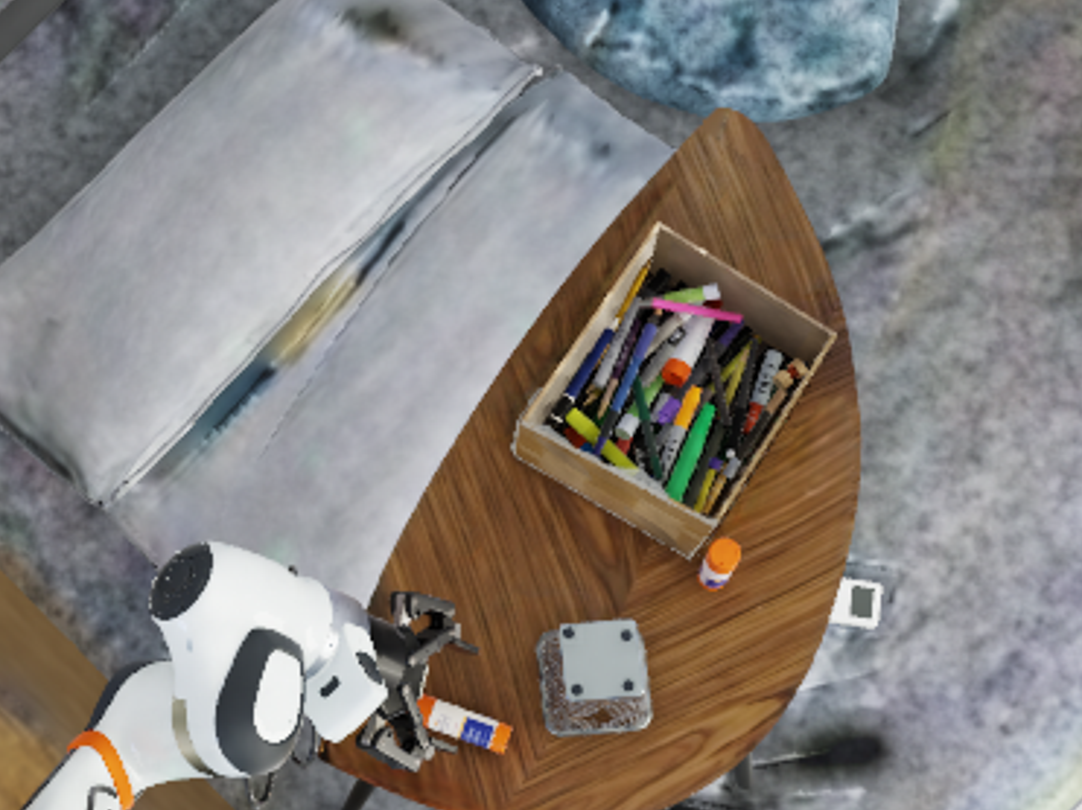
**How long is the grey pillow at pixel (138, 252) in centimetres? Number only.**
76

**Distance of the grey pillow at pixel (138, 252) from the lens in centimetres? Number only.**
225

